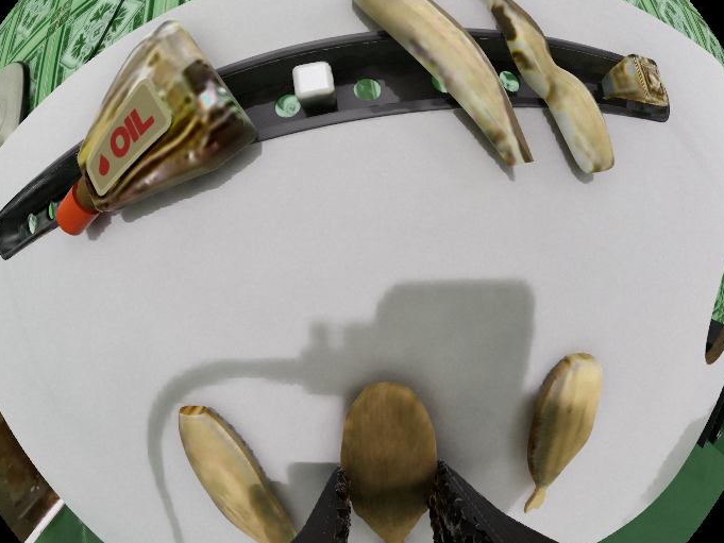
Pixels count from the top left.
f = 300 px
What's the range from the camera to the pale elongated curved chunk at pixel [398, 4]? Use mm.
43 mm
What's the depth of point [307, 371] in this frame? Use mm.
73 mm
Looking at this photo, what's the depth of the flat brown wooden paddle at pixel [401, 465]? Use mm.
70 mm
